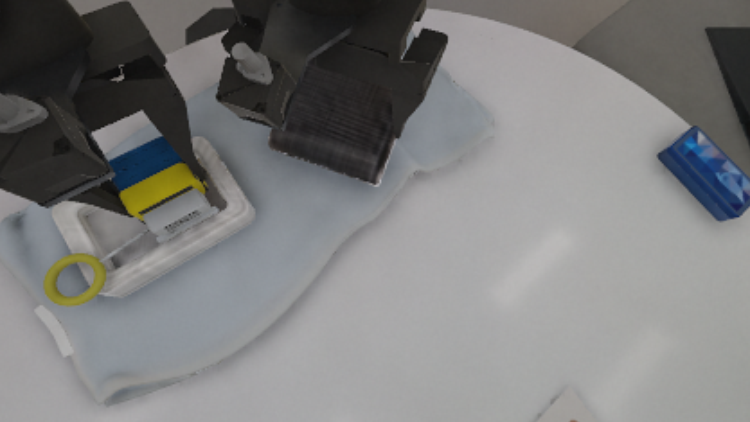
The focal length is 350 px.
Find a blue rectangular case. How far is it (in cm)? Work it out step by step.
Position in the image: (718, 184)
Endpoints: (674, 139), (744, 211)
Apparent span = √((744 - 674)² + (211 - 139)²) = 100 px
True span ≈ 9.3 cm
Distance = focal length × true span / apparent span = 350 × 9.3 / 100 = 32.6 cm
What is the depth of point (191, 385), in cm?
25.7
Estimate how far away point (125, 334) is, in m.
0.249
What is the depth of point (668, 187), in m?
0.361
